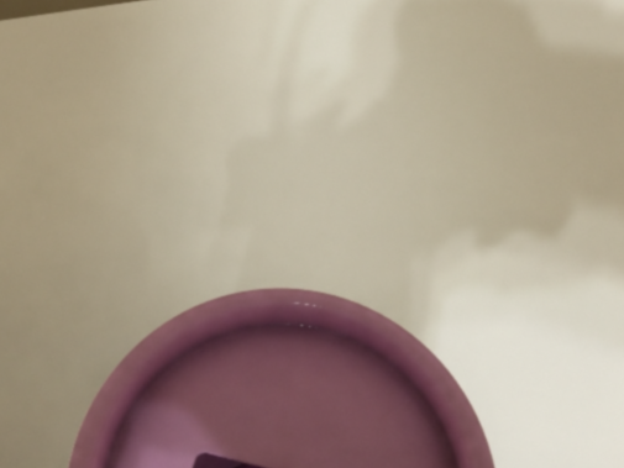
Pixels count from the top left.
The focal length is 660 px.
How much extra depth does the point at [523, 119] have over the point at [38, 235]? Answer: Approx. 48 millimeters.
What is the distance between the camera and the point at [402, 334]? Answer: Approx. 127 millimeters.
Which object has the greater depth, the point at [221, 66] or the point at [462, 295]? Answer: The point at [221, 66].
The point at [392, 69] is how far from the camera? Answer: Approx. 331 millimeters.
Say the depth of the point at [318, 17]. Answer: Approx. 353 millimeters.
